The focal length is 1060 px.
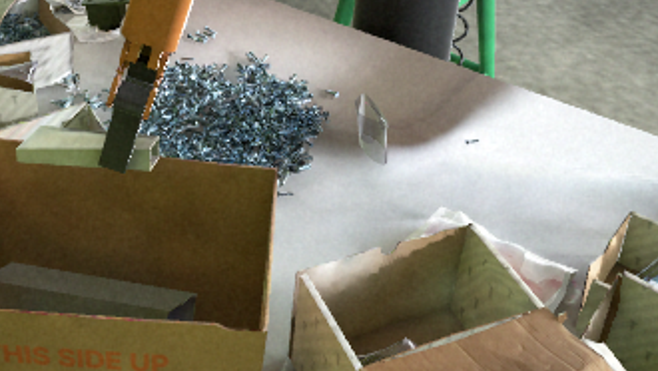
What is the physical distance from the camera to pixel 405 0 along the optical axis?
152.4 centimetres

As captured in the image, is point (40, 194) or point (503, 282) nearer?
point (40, 194)

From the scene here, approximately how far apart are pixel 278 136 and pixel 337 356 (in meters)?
0.448

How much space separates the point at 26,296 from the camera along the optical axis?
2.985 feet

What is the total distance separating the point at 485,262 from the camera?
1032 millimetres

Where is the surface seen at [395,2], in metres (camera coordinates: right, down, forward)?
(0.096, -0.262, 1.530)

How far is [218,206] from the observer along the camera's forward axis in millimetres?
940

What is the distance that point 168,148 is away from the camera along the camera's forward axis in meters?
1.294

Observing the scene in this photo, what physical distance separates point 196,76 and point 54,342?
690mm

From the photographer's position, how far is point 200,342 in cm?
76.6

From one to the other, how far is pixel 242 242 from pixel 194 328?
0.697 ft

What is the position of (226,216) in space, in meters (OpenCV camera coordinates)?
(-0.092, 0.028, 0.947)

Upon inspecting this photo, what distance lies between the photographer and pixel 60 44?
1353mm

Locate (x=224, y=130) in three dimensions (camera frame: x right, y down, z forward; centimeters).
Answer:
(-13.1, -6.9, 132.7)

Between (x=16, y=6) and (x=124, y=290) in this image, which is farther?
(x=16, y=6)

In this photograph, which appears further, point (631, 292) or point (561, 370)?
point (631, 292)

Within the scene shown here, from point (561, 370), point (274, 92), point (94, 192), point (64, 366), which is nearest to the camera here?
point (64, 366)

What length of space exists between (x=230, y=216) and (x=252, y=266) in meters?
0.061

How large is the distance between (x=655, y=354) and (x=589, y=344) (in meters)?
0.125

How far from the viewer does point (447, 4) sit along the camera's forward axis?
61.05 inches

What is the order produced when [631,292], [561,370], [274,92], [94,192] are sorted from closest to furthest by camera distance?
1. [561,370]
2. [94,192]
3. [631,292]
4. [274,92]

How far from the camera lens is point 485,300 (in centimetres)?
104.8

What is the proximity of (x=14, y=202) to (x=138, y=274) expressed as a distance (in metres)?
0.132
